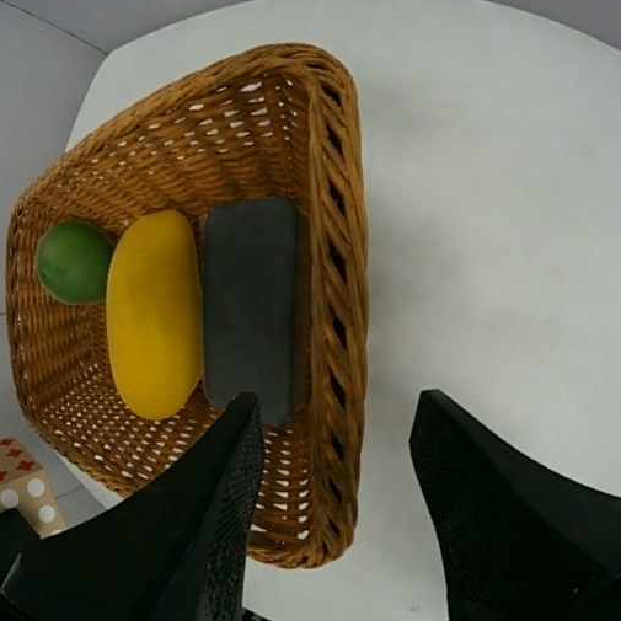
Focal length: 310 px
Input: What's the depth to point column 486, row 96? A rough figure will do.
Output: Approx. 5 inches
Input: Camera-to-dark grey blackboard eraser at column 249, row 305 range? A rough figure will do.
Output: Approx. 5 inches
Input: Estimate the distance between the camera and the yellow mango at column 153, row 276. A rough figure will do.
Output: Approx. 5 inches
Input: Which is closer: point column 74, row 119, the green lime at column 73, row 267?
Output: The green lime at column 73, row 267
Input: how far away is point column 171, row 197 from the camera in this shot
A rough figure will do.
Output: Approx. 6 inches
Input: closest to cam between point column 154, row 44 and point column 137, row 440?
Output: Point column 137, row 440
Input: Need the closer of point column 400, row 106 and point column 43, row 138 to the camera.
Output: Point column 400, row 106
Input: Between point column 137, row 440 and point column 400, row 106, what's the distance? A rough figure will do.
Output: Approx. 10 inches
